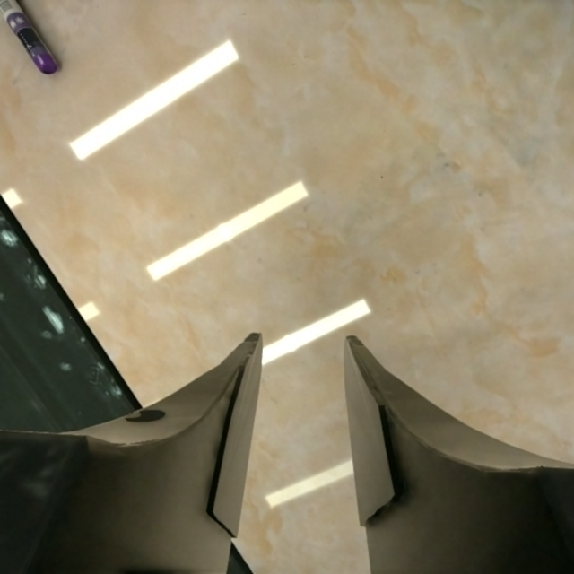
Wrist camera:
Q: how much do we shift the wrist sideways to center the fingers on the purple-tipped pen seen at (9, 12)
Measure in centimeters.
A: 17.3 cm left
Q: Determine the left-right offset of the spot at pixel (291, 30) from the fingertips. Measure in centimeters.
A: 1.4 cm left
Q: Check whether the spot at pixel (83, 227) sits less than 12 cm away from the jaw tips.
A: No
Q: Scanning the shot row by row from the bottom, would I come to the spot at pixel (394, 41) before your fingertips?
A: No
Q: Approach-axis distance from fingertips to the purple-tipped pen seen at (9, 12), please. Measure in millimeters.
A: 155 mm
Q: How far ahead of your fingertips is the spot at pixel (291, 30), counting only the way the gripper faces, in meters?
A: 0.163 m
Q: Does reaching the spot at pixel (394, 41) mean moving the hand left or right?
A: Right
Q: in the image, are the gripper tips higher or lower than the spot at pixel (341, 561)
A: Higher
